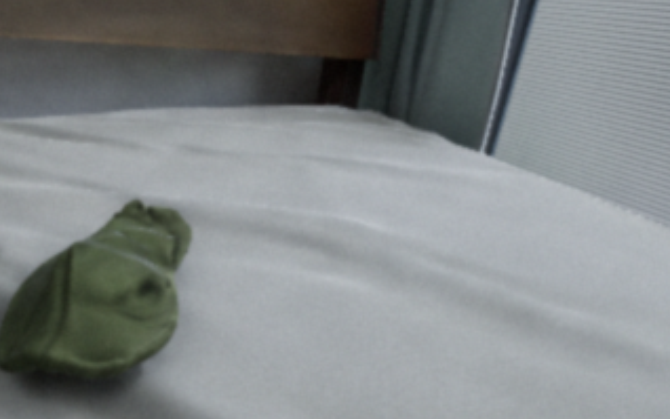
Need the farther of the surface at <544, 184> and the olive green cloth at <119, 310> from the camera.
The surface at <544, 184>

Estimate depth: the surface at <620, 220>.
70.8 cm

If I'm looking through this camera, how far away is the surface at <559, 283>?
51.0 cm

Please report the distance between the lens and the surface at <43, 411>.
24.4 cm

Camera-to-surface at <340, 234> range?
46.8 cm

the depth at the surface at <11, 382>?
25.3 cm

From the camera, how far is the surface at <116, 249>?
29.9 cm

